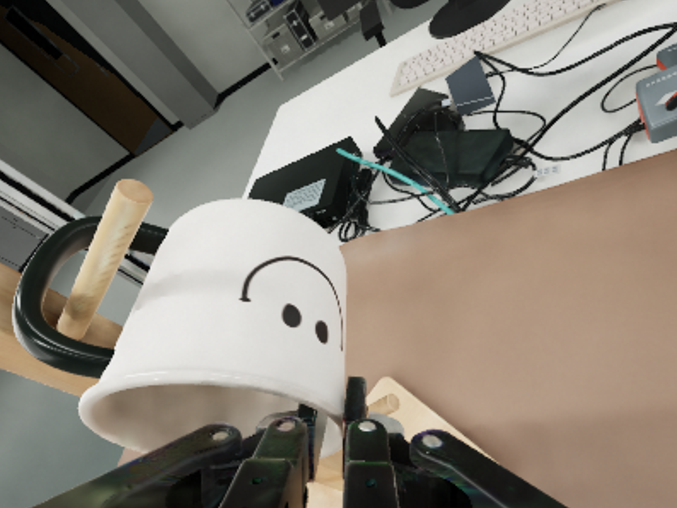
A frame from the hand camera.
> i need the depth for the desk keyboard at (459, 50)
77.3 centimetres
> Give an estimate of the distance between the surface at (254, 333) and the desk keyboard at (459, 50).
81.8 centimetres
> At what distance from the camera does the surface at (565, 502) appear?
26.8 centimetres
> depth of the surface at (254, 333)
12.3 centimetres
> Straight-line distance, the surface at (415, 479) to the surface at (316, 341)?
5.4 centimetres
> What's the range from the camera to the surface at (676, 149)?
39.0 centimetres
